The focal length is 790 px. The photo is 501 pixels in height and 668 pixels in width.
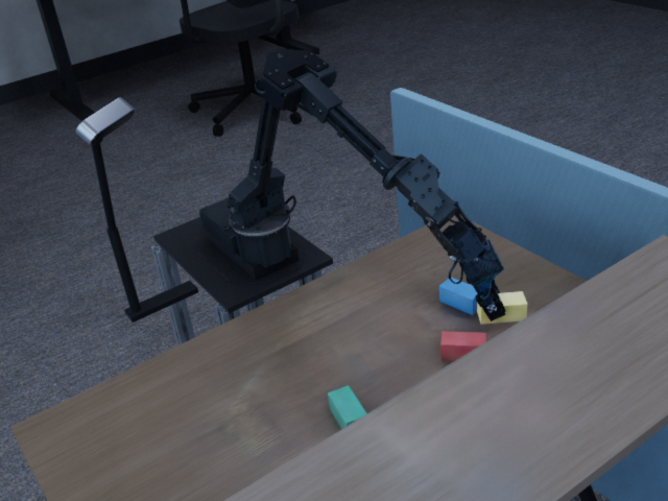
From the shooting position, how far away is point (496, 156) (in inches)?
61.60

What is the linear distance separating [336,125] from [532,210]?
647 mm

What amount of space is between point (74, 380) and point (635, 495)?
60.12 inches

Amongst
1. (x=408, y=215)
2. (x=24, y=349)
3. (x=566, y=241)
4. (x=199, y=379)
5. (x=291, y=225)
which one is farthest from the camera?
(x=291, y=225)

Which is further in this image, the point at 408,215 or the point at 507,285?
the point at 408,215

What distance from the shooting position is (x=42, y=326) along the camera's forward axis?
8.299 ft

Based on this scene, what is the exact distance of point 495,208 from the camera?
1630 mm

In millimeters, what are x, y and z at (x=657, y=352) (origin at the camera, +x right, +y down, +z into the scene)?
(351, 110, 857)

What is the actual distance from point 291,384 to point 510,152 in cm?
71.1

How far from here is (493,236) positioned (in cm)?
133.0

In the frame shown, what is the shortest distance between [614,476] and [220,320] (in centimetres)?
93.3

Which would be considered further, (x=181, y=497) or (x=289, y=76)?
(x=289, y=76)

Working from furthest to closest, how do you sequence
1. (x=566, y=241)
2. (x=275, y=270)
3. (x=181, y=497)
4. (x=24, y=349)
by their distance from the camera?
1. (x=24, y=349)
2. (x=566, y=241)
3. (x=275, y=270)
4. (x=181, y=497)

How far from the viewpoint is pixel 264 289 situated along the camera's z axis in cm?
125.6

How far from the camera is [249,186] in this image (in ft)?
3.95

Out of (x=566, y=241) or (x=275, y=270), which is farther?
(x=566, y=241)

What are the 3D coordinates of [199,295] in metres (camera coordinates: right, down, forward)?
(-0.439, 0.149, 2.581)

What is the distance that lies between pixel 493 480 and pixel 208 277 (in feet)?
2.27

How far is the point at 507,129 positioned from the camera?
1536 millimetres

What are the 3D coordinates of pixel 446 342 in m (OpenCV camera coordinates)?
(0.151, 0.125, 1.064)

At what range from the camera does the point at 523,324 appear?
92.0 cm

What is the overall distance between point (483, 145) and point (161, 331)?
1282mm

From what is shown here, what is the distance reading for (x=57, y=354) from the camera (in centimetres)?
239.6
